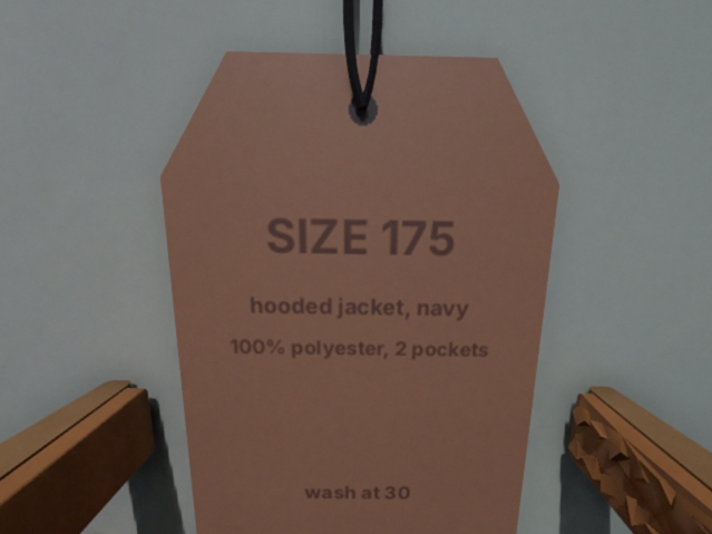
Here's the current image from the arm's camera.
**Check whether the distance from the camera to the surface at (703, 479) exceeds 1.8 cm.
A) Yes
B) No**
A)

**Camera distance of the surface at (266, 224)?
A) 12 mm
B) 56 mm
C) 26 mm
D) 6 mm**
B)

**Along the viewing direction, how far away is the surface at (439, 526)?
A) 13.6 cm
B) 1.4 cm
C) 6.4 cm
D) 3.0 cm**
C)

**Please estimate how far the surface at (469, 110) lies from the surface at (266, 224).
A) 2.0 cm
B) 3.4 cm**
B)

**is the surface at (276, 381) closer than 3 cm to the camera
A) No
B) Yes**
A)

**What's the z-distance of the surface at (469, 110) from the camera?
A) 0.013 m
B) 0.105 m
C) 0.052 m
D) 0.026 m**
C)

